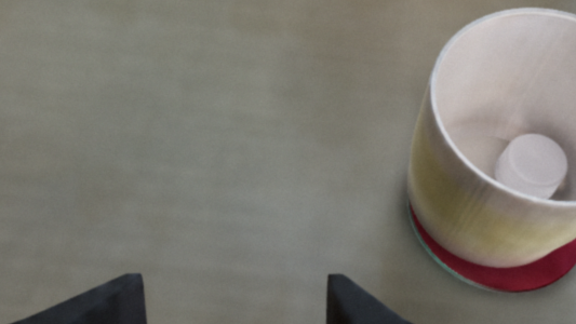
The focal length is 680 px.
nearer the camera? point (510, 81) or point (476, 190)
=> point (476, 190)
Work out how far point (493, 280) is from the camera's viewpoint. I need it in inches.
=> 13
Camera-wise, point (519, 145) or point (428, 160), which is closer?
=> point (428, 160)
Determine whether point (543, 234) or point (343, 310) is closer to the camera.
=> point (343, 310)
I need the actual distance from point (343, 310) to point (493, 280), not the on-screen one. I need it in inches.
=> 10
